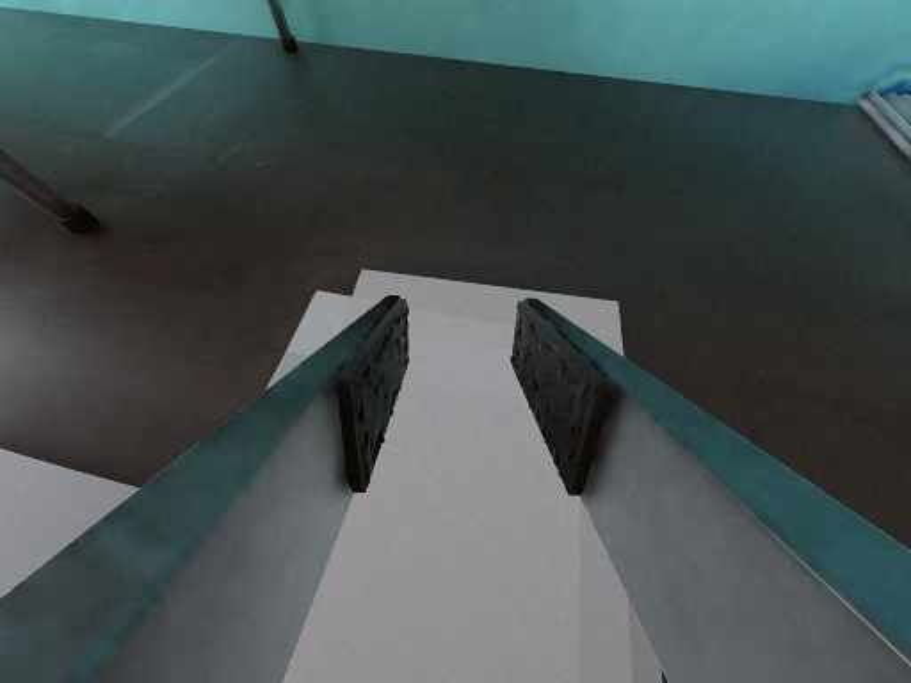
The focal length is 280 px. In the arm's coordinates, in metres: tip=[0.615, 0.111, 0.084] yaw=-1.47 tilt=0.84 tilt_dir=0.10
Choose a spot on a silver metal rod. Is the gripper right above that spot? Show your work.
Silver metal rod: pixel (885, 121)
Going straight down, the gripper lands at: (457, 379)
Offset right in the picture ≈ 0.370 m
Offset up in the picture ≈ 0.242 m
Picture right, in the arm's axes = (cos(yaw), sin(yaw)) = (cos(-1.47), sin(-1.47)) = (0.101, -0.995)
Picture up, in the arm's axes = (-sin(yaw), cos(yaw)) = (0.995, 0.101)
Move = offset right * picture right + offset up * picture up = 0.370 * (0.101, -0.995) + 0.242 * (0.995, 0.101) = (0.278, -0.344) m
Target = tip + move = (0.615, 0.111) + (0.278, -0.344) = (0.893, -0.233) m
Length of the move = sqrt(0.278^2 + (-0.344)^2) = 0.442 m
Lined up (within 0.02 m)? 0.442 >= 0.02, so no
